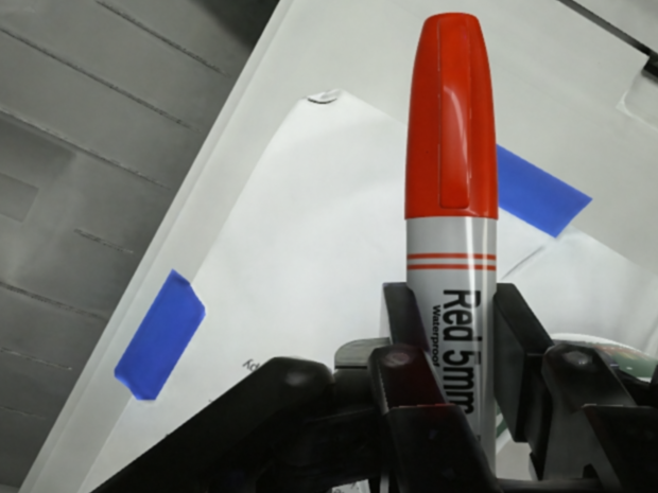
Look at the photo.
Q1. How far is point <602, 239> from where the picture was taken?
A1. Around 31.5 centimeters

Q2. How far is point <217, 196> from where the picture was taken?
A2. Around 31.3 centimeters

Q3. How far is point <131, 108> from where the picture was taken?
A3. Around 38.1 centimeters

Q4. How far is point <491, 457> from where the picture was taken?
A4. Around 15.7 centimeters

Q5. How far is point <557, 462> from where the picture was taken?
A5. Around 11.5 centimeters

Q6. How far is point <599, 157> from where the picture was taken?
A6. Around 30.9 centimeters

Q7. How far back from the lens is point <657, 222>?
A7. Around 31.3 centimeters

